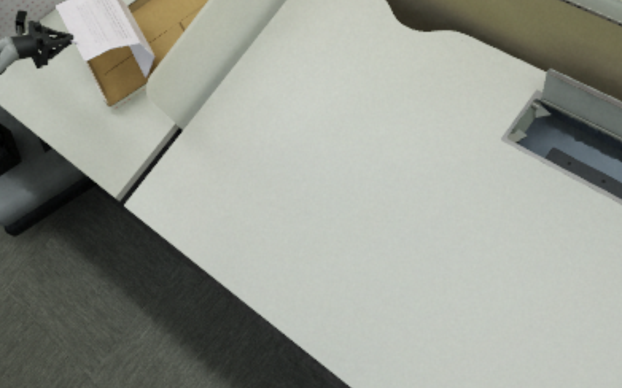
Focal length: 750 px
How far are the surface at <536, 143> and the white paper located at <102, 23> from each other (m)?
It comes to 1.09 m.
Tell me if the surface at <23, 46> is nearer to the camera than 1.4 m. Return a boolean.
false
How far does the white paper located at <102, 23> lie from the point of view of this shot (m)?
Maybe 1.85 m.
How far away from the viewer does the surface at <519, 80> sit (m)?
The depth is 1.68 m.
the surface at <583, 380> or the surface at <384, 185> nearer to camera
The surface at <583, 380> is closer to the camera.
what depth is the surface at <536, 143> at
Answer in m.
Approximately 1.75 m.
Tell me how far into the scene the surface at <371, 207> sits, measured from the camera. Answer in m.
I'd estimate 1.67 m.
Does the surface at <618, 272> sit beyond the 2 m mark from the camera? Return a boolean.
false
